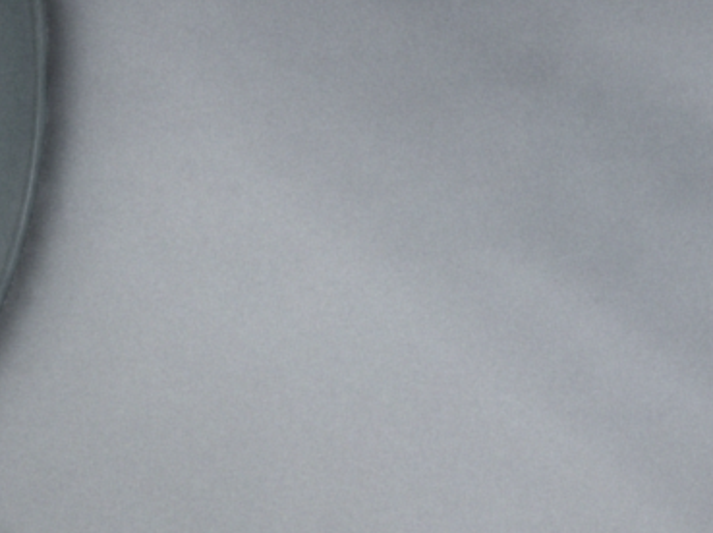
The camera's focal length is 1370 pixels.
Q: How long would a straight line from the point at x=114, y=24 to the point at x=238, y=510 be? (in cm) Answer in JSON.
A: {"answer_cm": 10.1}
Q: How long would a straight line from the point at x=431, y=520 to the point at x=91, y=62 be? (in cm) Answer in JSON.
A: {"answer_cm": 11.4}
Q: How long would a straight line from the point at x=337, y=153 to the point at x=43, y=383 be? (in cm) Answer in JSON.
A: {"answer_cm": 8.2}
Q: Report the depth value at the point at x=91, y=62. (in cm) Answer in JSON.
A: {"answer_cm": 27.7}
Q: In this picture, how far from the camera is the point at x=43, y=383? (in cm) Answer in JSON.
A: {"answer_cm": 28.6}
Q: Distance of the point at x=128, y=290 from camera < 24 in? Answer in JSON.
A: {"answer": true}
